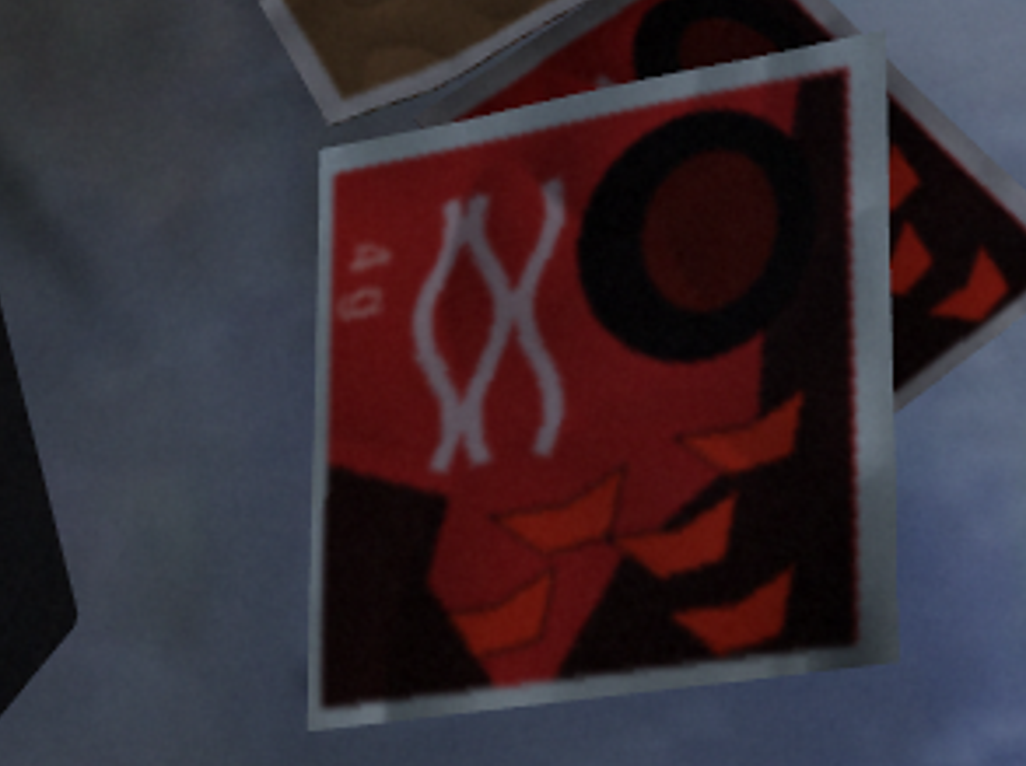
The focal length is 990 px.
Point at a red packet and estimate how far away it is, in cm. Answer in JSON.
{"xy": [646, 435], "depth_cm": 9.6}
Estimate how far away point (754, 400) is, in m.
0.097
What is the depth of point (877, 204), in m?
0.104
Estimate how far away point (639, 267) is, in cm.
10.1
